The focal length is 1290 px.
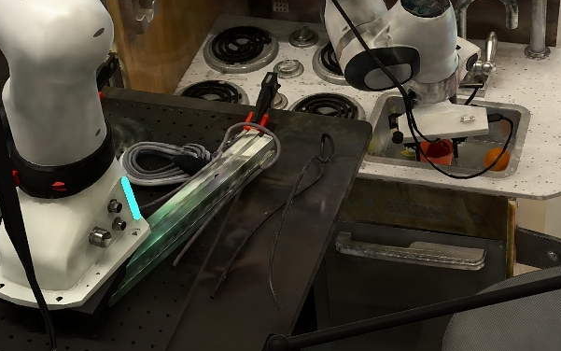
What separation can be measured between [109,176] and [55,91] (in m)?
0.177

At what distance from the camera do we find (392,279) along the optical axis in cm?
215.7

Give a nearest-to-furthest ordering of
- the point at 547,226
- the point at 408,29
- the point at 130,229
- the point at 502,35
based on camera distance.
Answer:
the point at 130,229
the point at 408,29
the point at 502,35
the point at 547,226

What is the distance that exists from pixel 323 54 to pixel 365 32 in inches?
15.80

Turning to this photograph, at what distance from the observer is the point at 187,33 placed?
2251 mm

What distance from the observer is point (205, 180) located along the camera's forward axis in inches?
66.91

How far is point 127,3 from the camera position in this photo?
196.0 centimetres

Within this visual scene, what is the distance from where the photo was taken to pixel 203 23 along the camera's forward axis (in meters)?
2.318

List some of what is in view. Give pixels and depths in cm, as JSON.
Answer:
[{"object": "tap lever", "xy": [487, 68], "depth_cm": 211.7}, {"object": "stove knob", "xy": [293, 66], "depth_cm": 223.2}, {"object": "coiled grey cable", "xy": [191, 163], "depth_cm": 173.3}, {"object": "hanging utensil", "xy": [273, 2], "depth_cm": 226.8}]

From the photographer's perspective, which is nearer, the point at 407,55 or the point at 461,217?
the point at 407,55

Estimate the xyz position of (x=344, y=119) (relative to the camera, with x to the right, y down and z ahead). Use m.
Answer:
(0.092, -0.079, 1.846)

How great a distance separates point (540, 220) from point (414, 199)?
1.554 ft

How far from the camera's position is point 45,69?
4.429 feet

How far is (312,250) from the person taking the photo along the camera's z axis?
1.653 metres

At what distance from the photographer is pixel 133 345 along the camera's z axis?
5.063ft

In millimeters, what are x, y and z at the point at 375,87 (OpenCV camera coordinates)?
(137, -127, 1860)

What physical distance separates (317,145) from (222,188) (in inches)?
7.17

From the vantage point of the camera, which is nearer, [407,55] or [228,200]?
[228,200]
